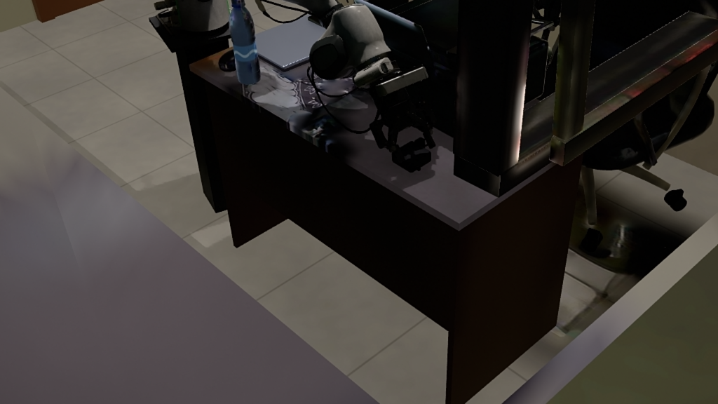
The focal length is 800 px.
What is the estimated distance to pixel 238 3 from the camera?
1936mm

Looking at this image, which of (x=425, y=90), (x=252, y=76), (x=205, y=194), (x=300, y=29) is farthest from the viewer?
(x=205, y=194)

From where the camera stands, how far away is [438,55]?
5.942ft

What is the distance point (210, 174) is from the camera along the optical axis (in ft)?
8.549

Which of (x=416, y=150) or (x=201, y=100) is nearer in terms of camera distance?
(x=416, y=150)

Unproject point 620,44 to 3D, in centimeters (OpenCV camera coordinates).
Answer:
(79.5, -47.9, 244.7)

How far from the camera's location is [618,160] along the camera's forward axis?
2262 millimetres

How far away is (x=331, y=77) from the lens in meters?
1.778

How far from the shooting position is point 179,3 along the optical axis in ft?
7.389

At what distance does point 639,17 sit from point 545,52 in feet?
2.282

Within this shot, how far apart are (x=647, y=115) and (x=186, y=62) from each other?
1368mm

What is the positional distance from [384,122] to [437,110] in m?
0.161

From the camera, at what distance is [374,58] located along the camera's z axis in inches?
67.28

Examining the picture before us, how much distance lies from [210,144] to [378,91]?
3.369 feet

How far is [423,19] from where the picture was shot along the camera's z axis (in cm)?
192.3

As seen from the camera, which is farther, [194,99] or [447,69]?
[194,99]

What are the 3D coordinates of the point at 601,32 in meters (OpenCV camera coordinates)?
(0.752, -0.524, 2.487)
